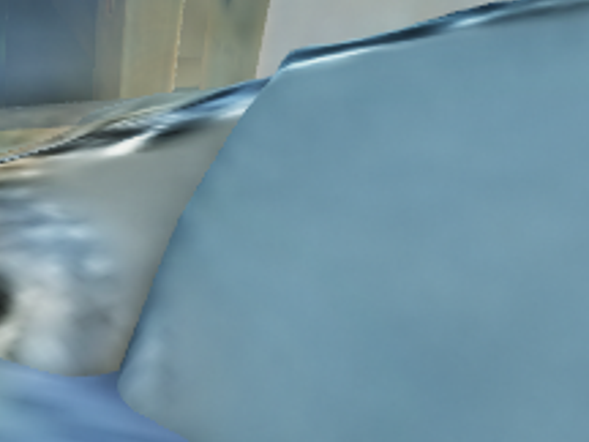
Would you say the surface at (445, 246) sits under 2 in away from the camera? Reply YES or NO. NO
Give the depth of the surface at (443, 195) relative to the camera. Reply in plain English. The image puts the surface at (443, 195) at a depth of 5.1 in.
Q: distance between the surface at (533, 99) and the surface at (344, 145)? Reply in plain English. The segment joining the surface at (533, 99) and the surface at (344, 145) has a length of 1.5 in.
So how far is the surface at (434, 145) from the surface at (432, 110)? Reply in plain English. Straight-line distance, the surface at (434, 145) to the surface at (432, 110): 0.6 in.
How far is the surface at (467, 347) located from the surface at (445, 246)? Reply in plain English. In the real scene, the surface at (467, 347) and the surface at (445, 246) are separated by 0.7 in, point to point.
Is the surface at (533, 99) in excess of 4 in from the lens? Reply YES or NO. YES
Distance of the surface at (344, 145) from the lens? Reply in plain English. The distance from the camera to the surface at (344, 145) is 5.7 in.
